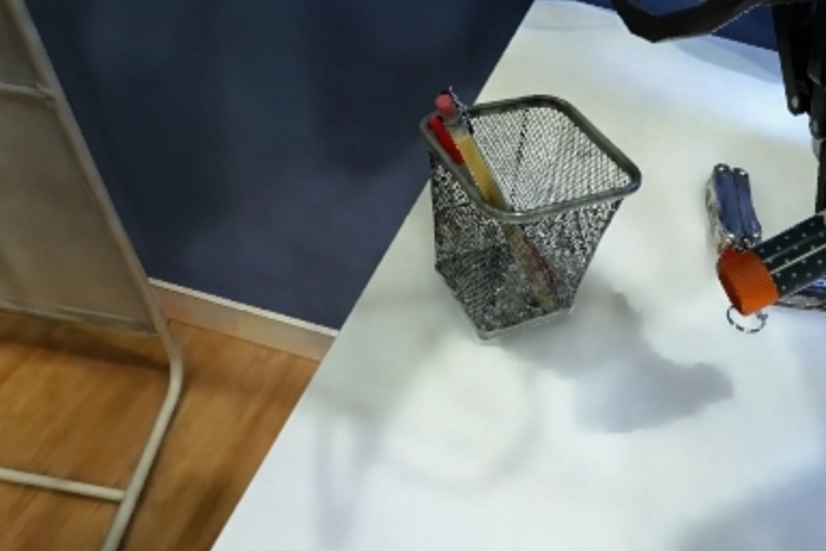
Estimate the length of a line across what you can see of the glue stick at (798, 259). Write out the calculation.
Real size ≈ 2.6 cm
Edge pixels: (783, 230), (811, 284)
Size in pixels = √((811 − 783)² + (284 − 230)²) = 61 px
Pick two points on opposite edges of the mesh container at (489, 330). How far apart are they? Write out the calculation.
Real size ≈ 13.4 cm
Edge pixels: (524, 97), (548, 320)
Size in pixels = √((548 − 524)² + (320 − 97)²) = 224 px
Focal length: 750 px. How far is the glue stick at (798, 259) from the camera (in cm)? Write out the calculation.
Depth = focal length × real size / size in pixels = 750 × 2.6 / 61 = 32.0 cm
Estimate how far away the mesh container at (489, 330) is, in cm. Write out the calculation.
Depth = focal length × real size / size in pixels = 750 × 13.4 / 224 = 44.9 cm
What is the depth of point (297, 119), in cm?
102.5
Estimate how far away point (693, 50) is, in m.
0.78
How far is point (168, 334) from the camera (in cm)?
121.0
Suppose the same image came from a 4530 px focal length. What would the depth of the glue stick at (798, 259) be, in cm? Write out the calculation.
Depth = focal length × real size / size in pixels = 4530 × 2.6 / 61 = 193.1 cm
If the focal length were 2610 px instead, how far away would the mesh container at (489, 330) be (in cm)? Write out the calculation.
Depth = focal length × real size / size in pixels = 2610 × 13.4 / 224 = 156.1 cm
